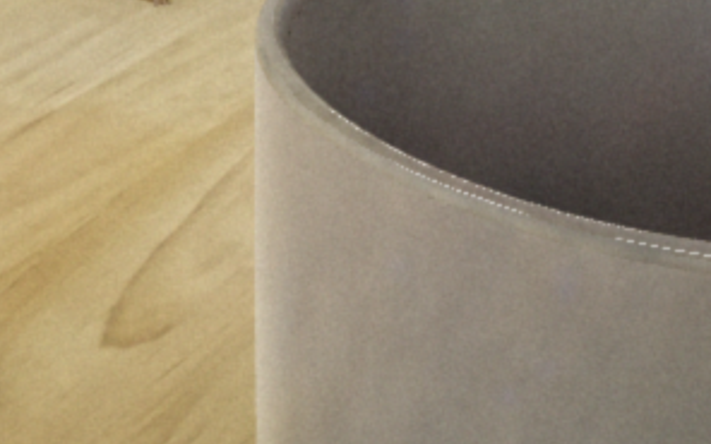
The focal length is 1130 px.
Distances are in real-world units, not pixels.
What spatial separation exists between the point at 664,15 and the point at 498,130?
1.05 inches

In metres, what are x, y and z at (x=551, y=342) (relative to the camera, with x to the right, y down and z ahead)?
(0.016, 0.010, 0.094)

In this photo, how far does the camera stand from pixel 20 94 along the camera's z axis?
1.278 feet

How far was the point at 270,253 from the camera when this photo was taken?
0.119m

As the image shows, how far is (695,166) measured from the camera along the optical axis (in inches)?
6.46

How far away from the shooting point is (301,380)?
4.64 inches

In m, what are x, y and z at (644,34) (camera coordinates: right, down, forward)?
(0.039, -0.025, 0.160)

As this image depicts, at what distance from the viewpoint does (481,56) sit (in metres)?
0.160

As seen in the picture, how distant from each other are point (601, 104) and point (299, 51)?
0.054 metres

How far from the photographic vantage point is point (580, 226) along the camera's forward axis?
8.9 cm

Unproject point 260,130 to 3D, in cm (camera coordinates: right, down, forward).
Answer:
(-1.0, -0.9, 11.6)

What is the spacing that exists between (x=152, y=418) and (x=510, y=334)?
172mm

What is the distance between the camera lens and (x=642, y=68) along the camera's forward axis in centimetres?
16.2

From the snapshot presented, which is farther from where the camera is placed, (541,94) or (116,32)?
(116,32)

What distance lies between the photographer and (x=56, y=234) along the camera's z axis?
31.5 centimetres

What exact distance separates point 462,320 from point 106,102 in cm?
31.3

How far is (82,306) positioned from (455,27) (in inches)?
6.39

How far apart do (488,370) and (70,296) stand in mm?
211

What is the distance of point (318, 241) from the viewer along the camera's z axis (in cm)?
10.7
